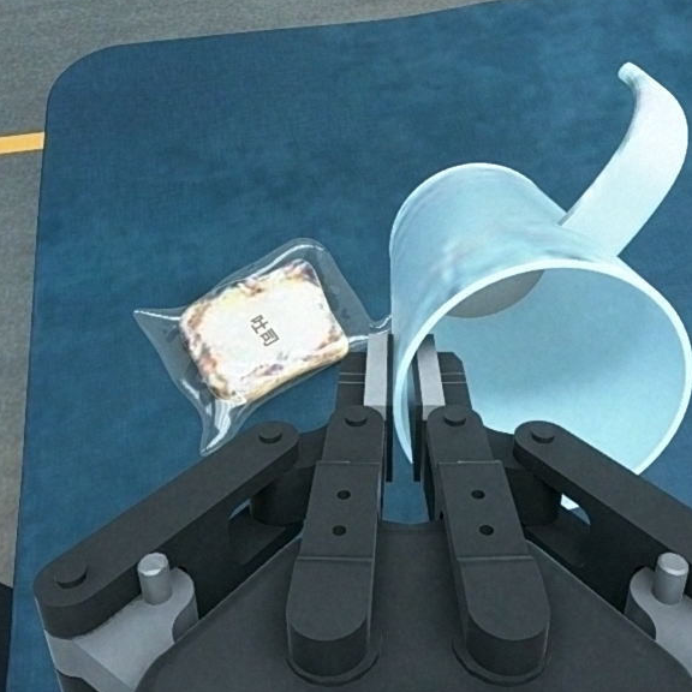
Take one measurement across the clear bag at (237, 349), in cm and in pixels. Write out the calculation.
Actual size ≈ 12.6 cm
Endpoints: (173, 381), (355, 293)
Apparent size = √((355 - 173)² + (381 - 293)²) = 202 px
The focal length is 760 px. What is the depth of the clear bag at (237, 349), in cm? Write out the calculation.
Depth = focal length · actual size / apparent size = 760 · 12.6 / 202 = 47.4 cm
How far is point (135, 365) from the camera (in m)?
0.483
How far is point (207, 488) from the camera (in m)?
0.145
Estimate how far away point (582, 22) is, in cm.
64.8
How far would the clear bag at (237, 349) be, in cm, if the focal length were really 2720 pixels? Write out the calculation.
Depth = focal length · actual size / apparent size = 2720 · 12.6 / 202 = 169.7 cm
